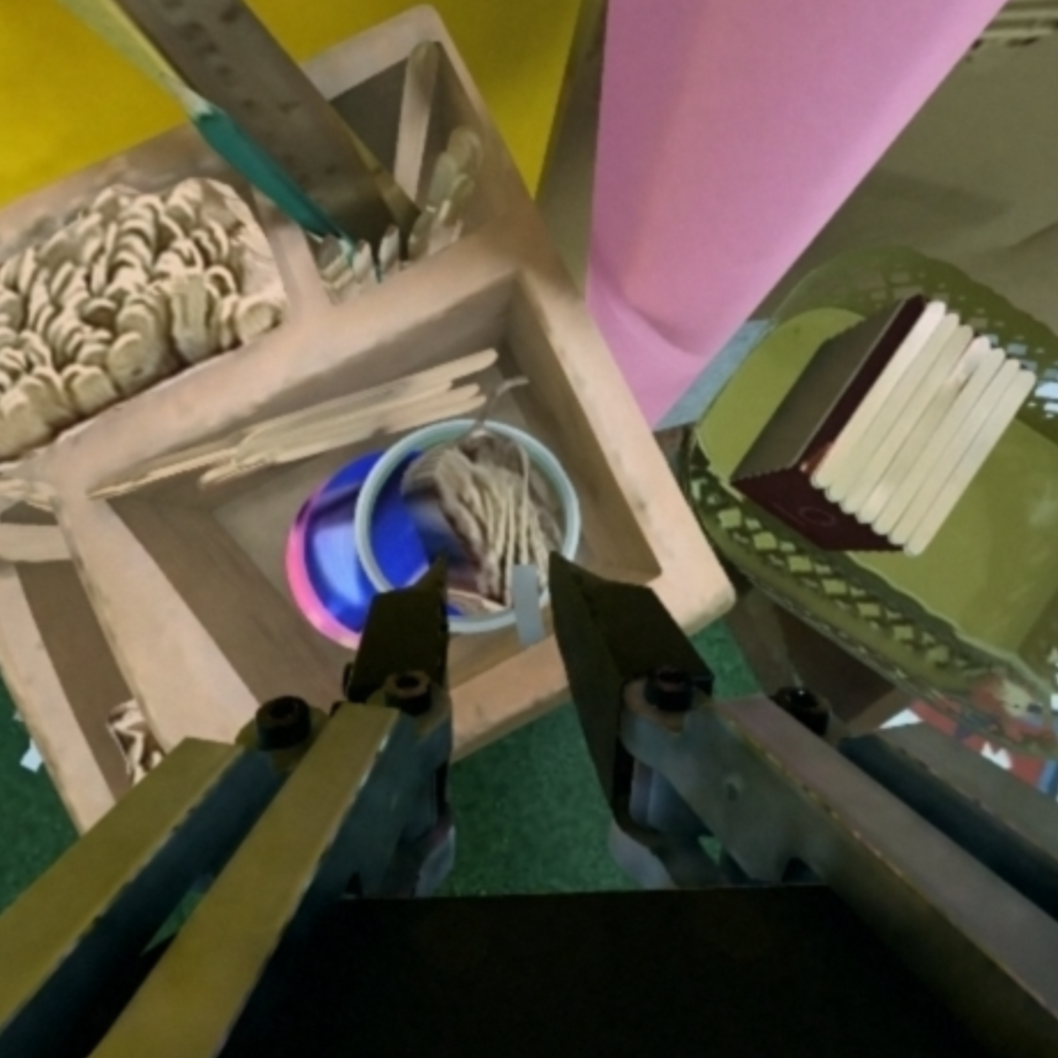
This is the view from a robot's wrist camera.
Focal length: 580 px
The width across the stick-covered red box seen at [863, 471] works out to 10.6 cm.
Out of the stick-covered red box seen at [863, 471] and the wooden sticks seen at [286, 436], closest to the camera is the wooden sticks.
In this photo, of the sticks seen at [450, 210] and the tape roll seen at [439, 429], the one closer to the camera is the sticks.
